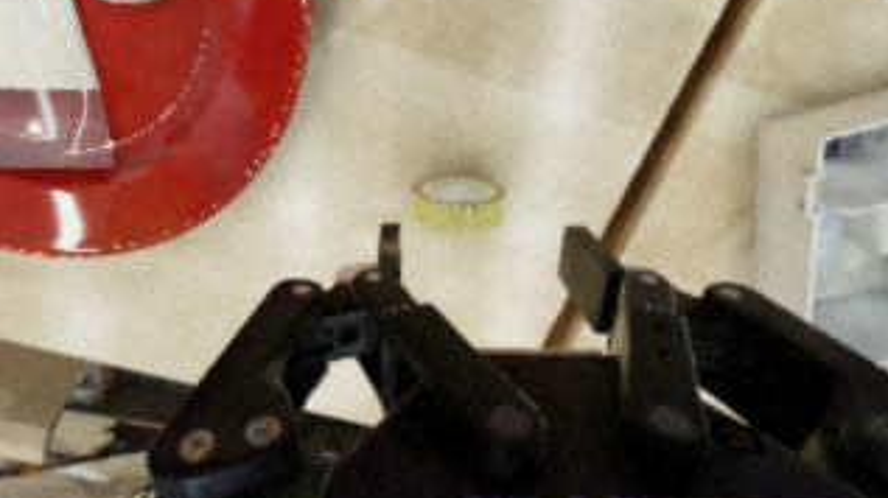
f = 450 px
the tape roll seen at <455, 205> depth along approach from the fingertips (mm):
28
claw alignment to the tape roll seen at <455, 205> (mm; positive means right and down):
(-6, -4)
